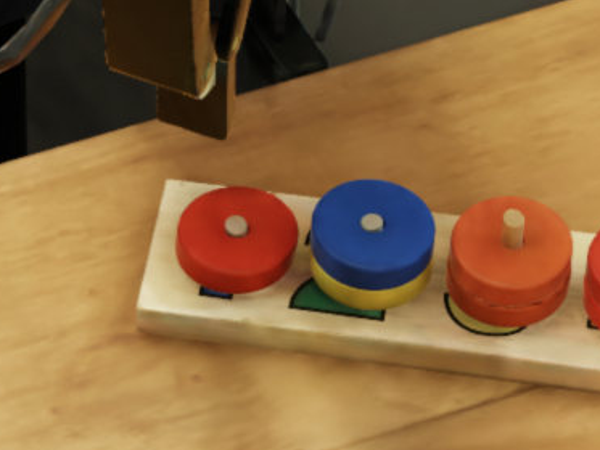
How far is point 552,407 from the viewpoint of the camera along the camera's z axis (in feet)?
3.858

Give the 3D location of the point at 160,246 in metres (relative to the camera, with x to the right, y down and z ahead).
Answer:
(-0.042, 0.006, 1.196)

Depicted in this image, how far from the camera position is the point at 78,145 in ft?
4.070

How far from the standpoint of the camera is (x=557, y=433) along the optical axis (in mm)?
1169

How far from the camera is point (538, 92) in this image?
1262mm

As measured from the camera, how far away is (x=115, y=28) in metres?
1.052

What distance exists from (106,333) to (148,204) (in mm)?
53

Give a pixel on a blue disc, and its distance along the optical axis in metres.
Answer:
(390, 249), 1.171 metres

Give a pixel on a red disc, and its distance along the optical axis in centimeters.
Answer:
(263,248), 118.4 centimeters

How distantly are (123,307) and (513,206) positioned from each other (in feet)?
0.397

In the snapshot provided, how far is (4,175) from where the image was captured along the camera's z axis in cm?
123.1

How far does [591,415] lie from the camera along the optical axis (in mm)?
1174

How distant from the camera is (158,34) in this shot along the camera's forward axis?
1.046 metres

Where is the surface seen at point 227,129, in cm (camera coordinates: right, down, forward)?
(-2.0, -2.7, 111.3)

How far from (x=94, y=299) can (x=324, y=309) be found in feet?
0.233
